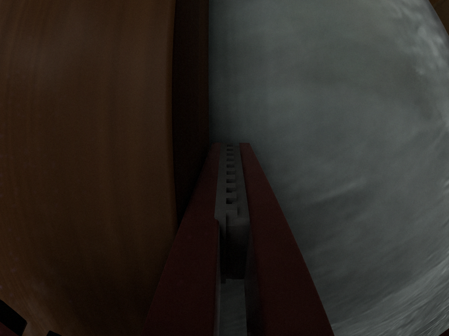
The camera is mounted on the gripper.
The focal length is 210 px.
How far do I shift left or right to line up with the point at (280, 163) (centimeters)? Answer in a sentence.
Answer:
I'd say 2.0 cm right.
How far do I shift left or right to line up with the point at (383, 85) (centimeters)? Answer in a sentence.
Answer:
I'd say 7.0 cm right.
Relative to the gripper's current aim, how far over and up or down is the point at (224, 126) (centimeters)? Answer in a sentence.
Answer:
Jog 0.2 cm left and 1.3 cm up.
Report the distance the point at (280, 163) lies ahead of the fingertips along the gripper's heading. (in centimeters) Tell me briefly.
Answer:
Still 0.7 cm.
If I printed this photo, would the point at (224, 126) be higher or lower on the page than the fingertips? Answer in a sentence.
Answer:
The point at (224, 126) is higher in the photo.
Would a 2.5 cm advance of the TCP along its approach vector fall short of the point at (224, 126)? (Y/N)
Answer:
N
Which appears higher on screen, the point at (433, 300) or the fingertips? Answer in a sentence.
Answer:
In the camera image, the fingertips appear higher than the point at (433, 300).
